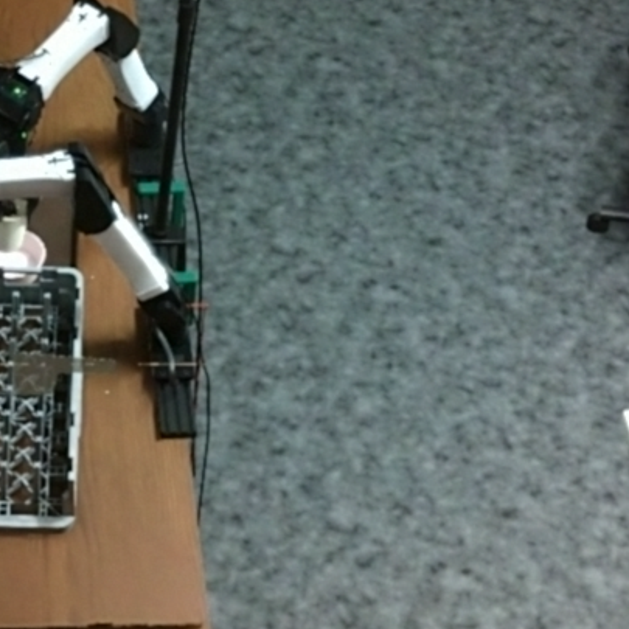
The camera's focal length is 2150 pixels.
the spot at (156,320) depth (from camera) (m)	3.65
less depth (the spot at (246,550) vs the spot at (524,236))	spot at (246,550)
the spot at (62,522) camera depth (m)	3.42
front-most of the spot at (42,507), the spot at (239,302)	spot at (42,507)
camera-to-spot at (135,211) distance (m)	3.93
